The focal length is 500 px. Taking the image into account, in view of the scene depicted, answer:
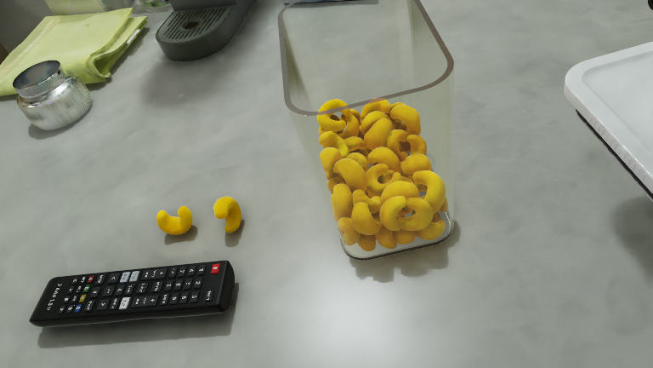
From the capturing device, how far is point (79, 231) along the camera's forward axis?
0.490m

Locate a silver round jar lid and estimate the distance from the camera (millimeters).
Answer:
(37, 76), 615 millimeters

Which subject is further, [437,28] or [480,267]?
[437,28]

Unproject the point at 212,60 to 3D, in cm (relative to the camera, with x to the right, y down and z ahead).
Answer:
(-15.4, -16.7, 67.3)

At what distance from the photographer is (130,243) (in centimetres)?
46.2

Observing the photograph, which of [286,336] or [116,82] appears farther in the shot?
[116,82]

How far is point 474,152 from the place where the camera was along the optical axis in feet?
1.466

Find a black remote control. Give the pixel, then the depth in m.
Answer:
[151,286], 0.391 m

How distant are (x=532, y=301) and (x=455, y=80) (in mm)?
268

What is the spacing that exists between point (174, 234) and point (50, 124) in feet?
0.988

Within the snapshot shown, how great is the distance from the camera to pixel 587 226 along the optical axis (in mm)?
369

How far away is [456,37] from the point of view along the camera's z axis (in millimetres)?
584

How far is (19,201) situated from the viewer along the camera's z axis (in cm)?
54.6

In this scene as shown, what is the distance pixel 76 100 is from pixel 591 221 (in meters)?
0.593

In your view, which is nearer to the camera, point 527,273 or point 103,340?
point 527,273

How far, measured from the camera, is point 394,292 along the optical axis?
0.366 m

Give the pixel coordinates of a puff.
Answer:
(235, 216)

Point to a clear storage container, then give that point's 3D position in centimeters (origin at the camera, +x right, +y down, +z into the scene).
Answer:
[402,175], at (5.0, -0.6, 32.3)

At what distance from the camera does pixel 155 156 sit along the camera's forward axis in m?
0.549

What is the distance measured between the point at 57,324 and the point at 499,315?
1.111 feet

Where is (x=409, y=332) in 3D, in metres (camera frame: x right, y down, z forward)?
(0.057, 0.102, 0.341)
